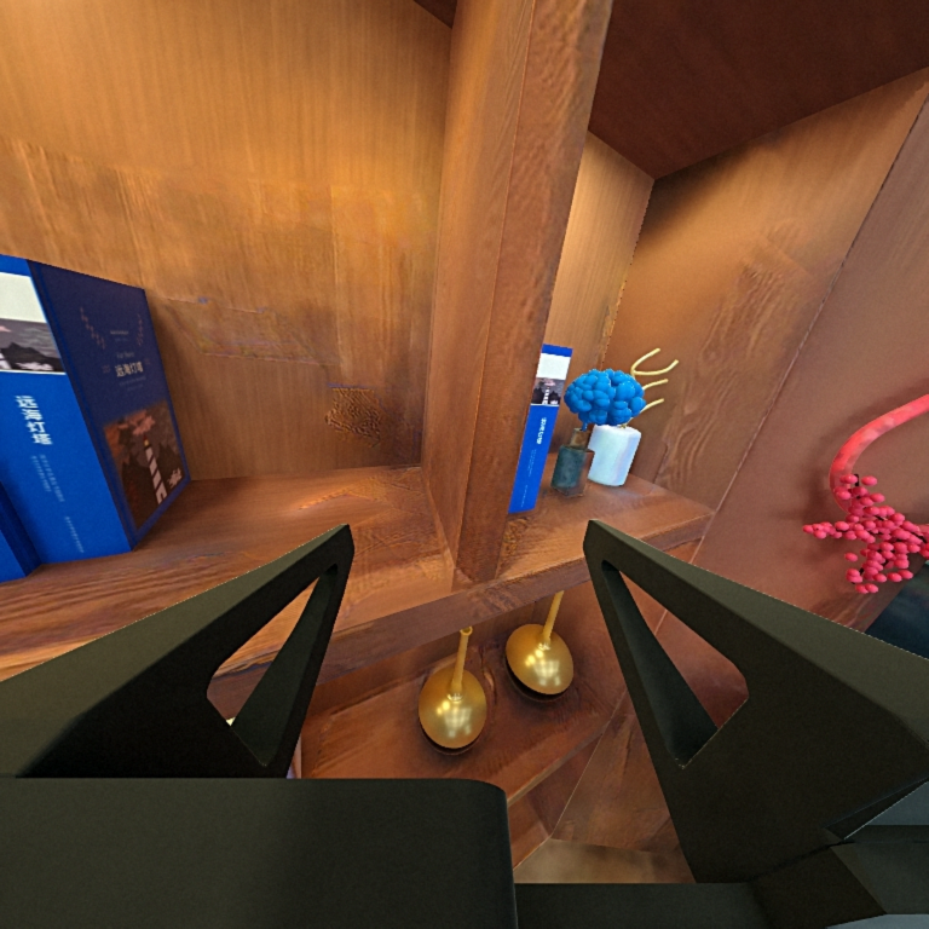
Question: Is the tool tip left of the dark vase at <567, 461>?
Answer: Yes

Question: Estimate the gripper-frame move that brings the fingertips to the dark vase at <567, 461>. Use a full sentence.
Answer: The gripper should go 16 centimetres to the right, 13 centimetres down and 31 centimetres forward.

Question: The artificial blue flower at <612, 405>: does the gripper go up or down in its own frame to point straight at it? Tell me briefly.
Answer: Go down.

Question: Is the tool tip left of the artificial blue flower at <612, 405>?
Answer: Yes

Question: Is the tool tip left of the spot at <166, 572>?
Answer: No

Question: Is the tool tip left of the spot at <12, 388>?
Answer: No

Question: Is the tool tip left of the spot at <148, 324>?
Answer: No

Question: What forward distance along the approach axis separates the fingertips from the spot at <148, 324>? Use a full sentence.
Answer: Looking down the gripper's axis, the fingertips are behind the spot at <148, 324> by 24 centimetres.

